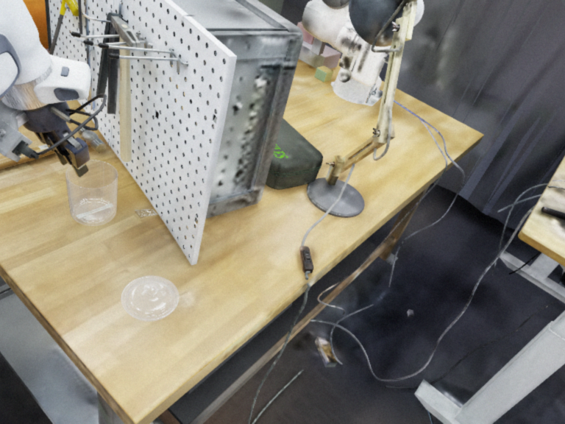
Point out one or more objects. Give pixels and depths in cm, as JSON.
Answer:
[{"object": "clear round lid", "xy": [135, 301], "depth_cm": 71.6}, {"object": "desk lamp", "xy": [392, 19], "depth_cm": 89.7}, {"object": "clear plastic container", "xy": [97, 185], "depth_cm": 87.2}, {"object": "wooden handled hammer", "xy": [123, 88], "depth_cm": 79.4}]

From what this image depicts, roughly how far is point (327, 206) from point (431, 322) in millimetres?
1095

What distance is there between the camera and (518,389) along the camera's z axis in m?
1.285

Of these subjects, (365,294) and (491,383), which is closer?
(491,383)

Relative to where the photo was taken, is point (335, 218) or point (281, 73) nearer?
point (281, 73)

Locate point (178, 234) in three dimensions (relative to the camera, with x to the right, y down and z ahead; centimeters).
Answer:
(-20.0, 4.3, 84.3)

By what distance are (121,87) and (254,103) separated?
240 millimetres

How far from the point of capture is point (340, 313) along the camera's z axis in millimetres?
1789

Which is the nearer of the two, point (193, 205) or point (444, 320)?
point (193, 205)

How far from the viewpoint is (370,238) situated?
2.207 metres

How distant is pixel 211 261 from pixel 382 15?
613 millimetres

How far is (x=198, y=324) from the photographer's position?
2.397 ft

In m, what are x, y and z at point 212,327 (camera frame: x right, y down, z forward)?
(-0.116, 0.194, 0.733)

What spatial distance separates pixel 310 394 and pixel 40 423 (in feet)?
2.677

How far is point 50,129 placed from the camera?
693 millimetres

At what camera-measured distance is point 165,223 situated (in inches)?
34.72

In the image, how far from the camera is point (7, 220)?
802mm

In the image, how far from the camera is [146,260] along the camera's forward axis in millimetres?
807
